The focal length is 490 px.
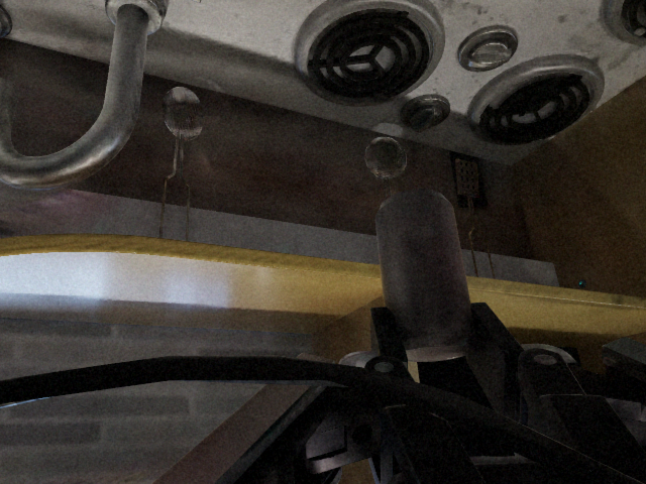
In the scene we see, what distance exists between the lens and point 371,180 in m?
0.53

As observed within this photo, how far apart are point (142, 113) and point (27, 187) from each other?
0.641 feet

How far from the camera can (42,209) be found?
13.55 inches

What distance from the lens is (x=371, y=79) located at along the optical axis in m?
0.46

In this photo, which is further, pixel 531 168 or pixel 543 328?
pixel 531 168

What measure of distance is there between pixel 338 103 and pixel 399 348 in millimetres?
394

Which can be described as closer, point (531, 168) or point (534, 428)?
point (534, 428)

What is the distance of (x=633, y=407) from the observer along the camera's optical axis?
0.363ft

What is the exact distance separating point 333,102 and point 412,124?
0.317 ft

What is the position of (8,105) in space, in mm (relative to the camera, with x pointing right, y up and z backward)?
(-186, 81, -287)

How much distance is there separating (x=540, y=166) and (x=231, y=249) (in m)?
0.48

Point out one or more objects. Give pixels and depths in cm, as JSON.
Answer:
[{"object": "hanging spatula", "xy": [461, 192], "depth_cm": 49.6}, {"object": "faucet", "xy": [95, 151], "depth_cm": 26.0}, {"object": "stove knob", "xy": [482, 51], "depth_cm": 44.1}]

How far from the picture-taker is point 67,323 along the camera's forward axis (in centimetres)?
32.3

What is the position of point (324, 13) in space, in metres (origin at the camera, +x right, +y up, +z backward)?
(0.001, 0.183, -0.394)

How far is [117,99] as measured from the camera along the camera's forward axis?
0.882 feet

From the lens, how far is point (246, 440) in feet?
0.29

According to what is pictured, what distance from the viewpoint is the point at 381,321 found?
15.1 centimetres

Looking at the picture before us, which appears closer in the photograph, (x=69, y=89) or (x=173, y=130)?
(x=173, y=130)
